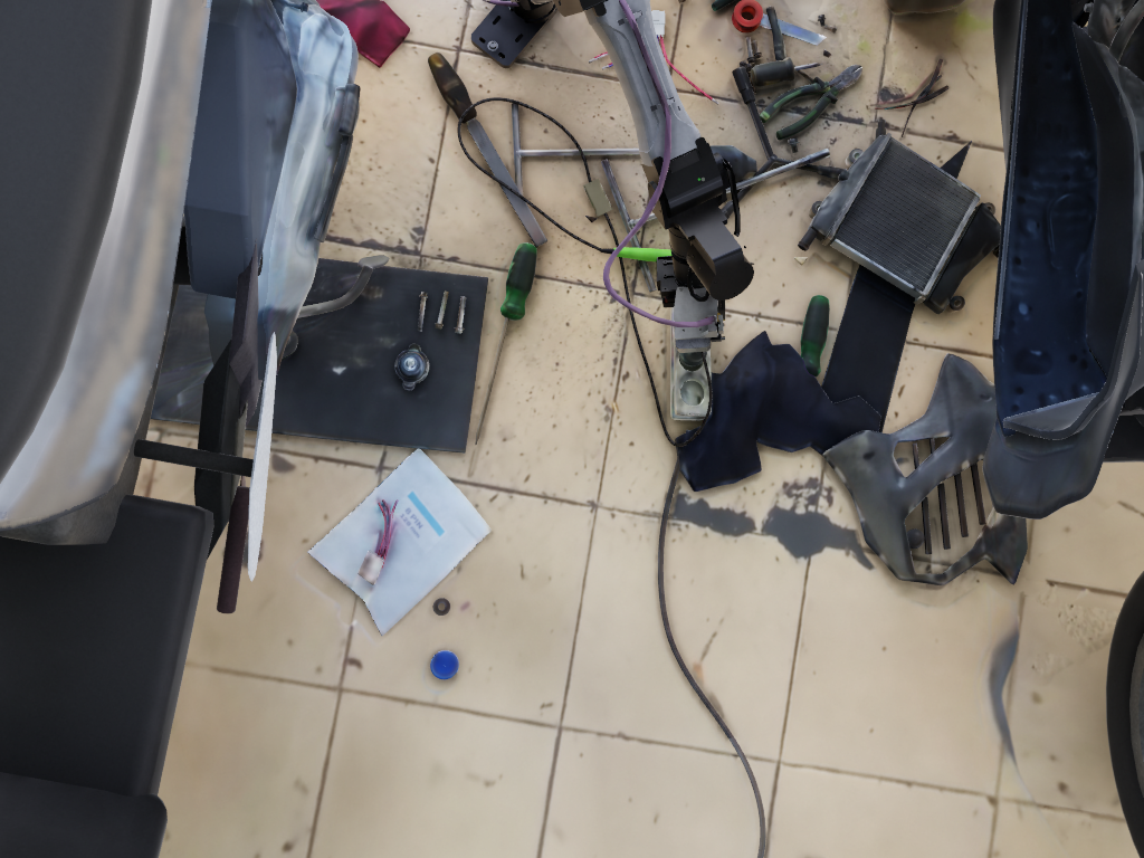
What distance is the louvred cover at (875, 502) from the camera at?
A) 2.72 m B) 0.54 m C) 1.58 m D) 0.92 m
C
width of the parts bag?
A) 0.27 m B) 0.13 m C) 0.19 m D) 0.39 m
C
